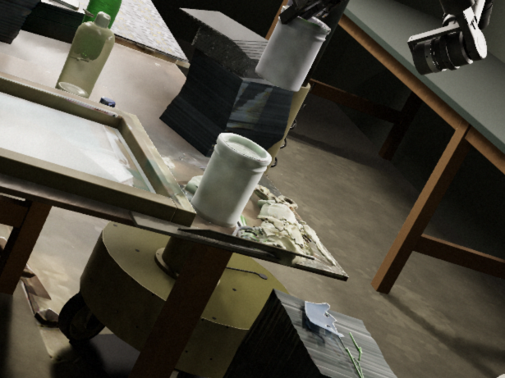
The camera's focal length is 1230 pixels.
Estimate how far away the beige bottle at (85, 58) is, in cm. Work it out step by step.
True span ≈ 8.0 cm
Endpoints: (69, 52), (104, 66)
Apparent span = sqrt((104 - 69)^2 + (66 - 52)^2) = 38 px
Depth = focal length * true span / apparent span = 1230 * 8.0 / 38 = 258.9 cm
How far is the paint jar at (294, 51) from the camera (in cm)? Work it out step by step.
True span ≈ 10.3 cm
Endpoints: (270, 38), (313, 61)
Apparent span = sqrt((313 - 270)^2 + (61 - 38)^2) = 49 px
Depth = focal length * true span / apparent span = 1230 * 10.3 / 49 = 258.6 cm
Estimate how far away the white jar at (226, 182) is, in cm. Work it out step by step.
True span ≈ 15.3 cm
Endpoints: (207, 222), (241, 154)
Apparent span = sqrt((241 - 207)^2 + (222 - 154)^2) = 76 px
Depth = focal length * true span / apparent span = 1230 * 15.3 / 76 = 247.6 cm
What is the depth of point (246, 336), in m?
2.749
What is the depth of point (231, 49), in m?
2.749
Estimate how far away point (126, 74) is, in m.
3.087
